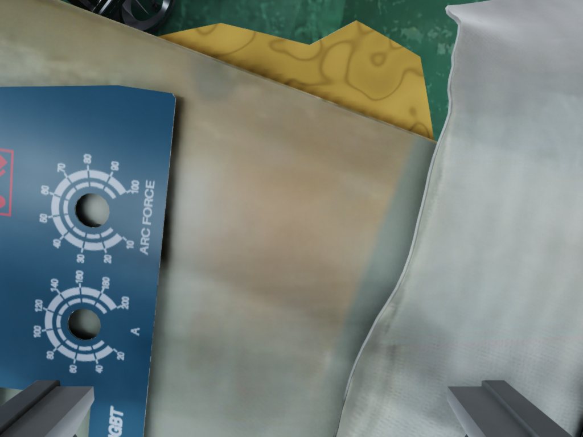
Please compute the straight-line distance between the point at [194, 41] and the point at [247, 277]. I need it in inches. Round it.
18 inches
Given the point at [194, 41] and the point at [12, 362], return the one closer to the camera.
the point at [12, 362]
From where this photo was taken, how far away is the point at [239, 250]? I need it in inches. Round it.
3 inches
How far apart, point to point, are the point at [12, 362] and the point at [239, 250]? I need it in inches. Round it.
3 inches
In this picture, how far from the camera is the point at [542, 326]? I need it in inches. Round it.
3 inches
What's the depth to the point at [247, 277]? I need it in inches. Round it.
3 inches
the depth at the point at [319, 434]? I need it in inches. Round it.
4 inches
